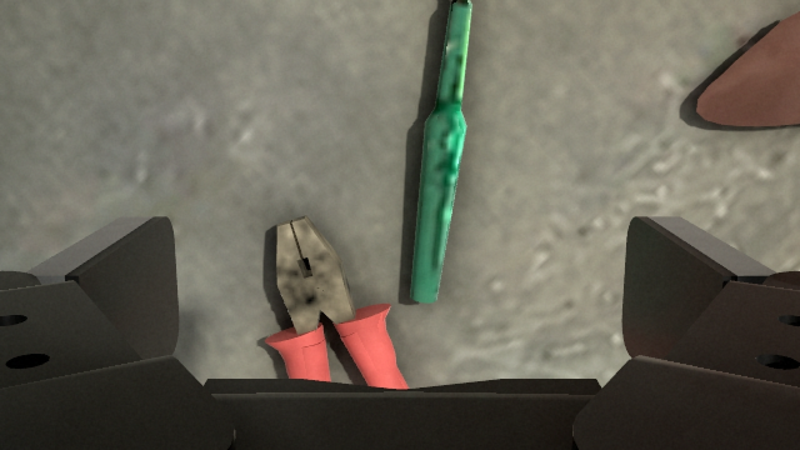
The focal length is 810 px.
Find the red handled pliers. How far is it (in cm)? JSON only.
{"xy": [303, 359], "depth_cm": 32.2}
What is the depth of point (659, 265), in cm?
11.2
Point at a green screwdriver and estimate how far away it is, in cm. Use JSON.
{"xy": [433, 174], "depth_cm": 30.2}
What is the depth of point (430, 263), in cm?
31.3
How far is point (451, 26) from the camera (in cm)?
29.0
